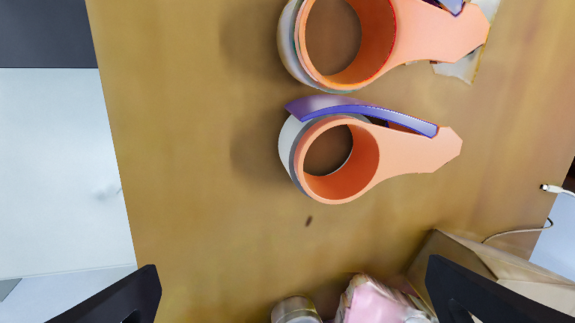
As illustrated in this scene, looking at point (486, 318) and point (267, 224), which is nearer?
point (486, 318)

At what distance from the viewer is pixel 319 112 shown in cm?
21.0

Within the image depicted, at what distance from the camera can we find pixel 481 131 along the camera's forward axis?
0.326 meters

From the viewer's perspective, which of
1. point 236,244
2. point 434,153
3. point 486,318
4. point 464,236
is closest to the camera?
point 486,318

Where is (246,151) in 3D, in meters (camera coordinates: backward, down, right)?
(-0.270, -0.010, -0.040)

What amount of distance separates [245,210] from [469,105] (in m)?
0.270

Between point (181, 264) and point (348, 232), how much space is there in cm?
19.2

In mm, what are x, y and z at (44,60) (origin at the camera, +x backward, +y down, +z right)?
(-626, -226, -545)

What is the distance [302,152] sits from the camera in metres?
0.219

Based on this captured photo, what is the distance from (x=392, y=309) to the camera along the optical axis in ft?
1.074

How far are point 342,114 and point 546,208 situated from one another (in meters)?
0.385

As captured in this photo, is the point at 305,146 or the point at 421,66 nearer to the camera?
the point at 305,146

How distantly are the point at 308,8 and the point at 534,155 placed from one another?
36.4cm

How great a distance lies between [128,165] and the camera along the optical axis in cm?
25.0

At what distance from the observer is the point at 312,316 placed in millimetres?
324

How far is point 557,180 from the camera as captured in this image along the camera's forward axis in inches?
15.17

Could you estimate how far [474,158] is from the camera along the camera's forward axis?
0.337 metres
